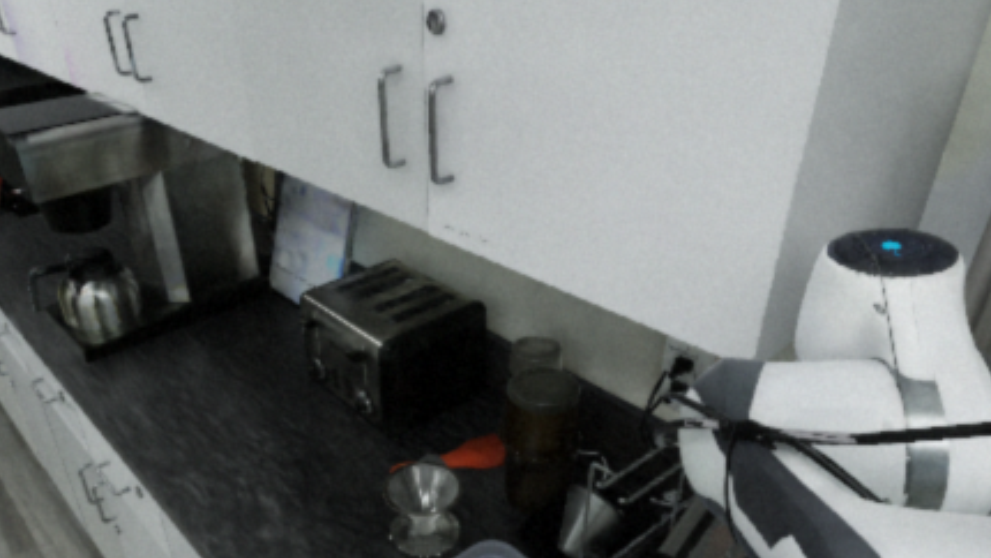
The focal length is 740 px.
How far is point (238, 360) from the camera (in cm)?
149.9
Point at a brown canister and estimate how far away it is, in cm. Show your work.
Position in the image: (531, 413)
Edge pixels: (540, 367), (540, 463)
Size in the image = 463 - 367 = 96 px
Physical size ≈ 13.5 cm
Depth = focal length · physical size / size in the image = 740 · 13.5 / 96 = 104.1 cm
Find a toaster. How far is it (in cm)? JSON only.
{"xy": [392, 363], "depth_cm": 118.9}
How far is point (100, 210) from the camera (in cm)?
146.5
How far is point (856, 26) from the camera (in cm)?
49.1
